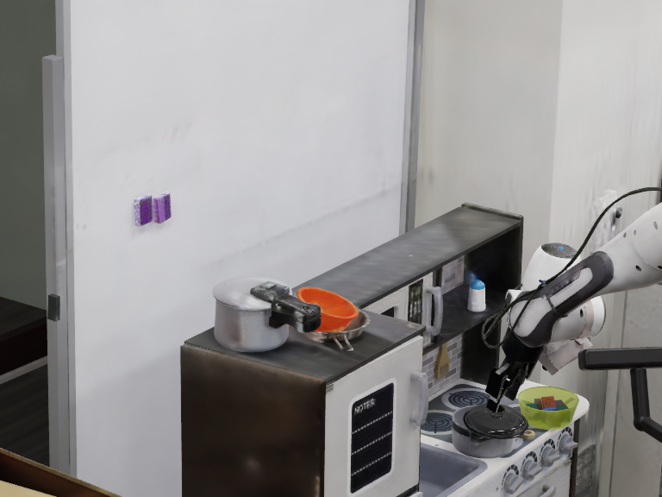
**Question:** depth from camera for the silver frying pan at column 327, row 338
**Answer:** 11.5 feet.

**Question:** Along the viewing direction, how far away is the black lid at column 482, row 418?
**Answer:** 12.9 feet.

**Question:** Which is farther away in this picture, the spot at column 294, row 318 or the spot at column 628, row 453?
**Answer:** The spot at column 628, row 453.

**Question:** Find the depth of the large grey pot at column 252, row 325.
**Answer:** 11.3 feet.

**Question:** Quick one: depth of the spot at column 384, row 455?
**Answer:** 11.7 feet.

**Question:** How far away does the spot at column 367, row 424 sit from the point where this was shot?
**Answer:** 11.5 feet.

